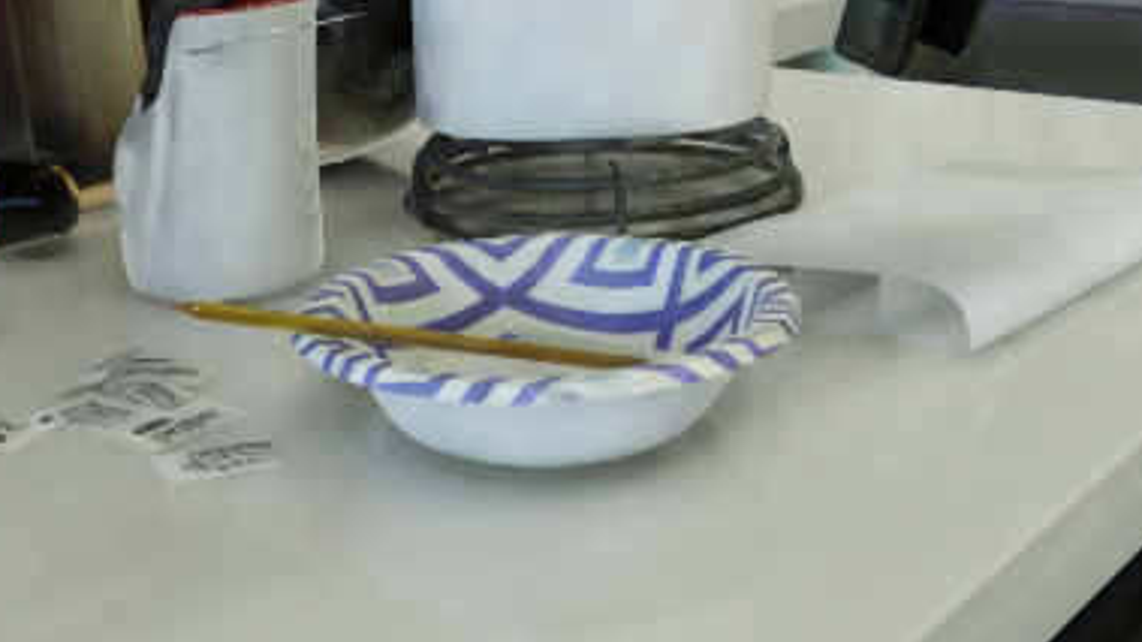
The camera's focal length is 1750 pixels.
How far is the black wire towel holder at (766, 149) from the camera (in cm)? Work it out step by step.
True span ≈ 16.4 cm
Edges: (407, 195), (797, 174)
Apparent span = √((797 − 407)² + (195 − 174)²) = 391 px
Distance = focal length × true span ÷ apparent span = 1750 × 16.4 ÷ 391 = 73.4 cm
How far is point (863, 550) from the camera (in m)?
0.445
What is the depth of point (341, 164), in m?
0.854
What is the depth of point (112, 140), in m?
0.813
